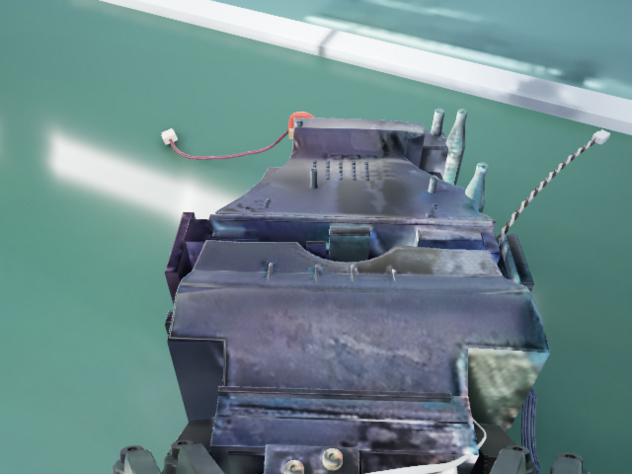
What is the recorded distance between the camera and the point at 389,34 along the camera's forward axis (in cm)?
59.5

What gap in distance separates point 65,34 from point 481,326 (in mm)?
576

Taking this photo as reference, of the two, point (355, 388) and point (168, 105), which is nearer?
point (355, 388)

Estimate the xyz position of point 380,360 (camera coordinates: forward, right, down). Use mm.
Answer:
(185, 22, 42)

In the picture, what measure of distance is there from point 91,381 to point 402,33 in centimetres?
46.9

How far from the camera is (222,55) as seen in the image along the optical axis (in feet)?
1.854

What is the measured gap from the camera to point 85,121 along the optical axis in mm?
490

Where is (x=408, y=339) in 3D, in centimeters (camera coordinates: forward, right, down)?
(18.8, 3.2, 3.5)

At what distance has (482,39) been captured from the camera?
1.929ft

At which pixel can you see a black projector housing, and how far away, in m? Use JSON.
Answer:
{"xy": [354, 307], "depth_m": 0.191}

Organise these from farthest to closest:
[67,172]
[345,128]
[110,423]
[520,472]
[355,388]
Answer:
[67,172] > [110,423] > [345,128] > [355,388] > [520,472]

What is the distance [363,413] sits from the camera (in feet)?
0.531

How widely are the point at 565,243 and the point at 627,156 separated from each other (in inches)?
5.02

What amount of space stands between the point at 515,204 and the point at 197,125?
277 mm

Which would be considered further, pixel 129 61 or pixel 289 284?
pixel 129 61

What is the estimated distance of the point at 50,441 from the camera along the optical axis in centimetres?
30.1

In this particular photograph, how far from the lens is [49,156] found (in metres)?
0.459

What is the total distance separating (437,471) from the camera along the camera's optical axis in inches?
5.79
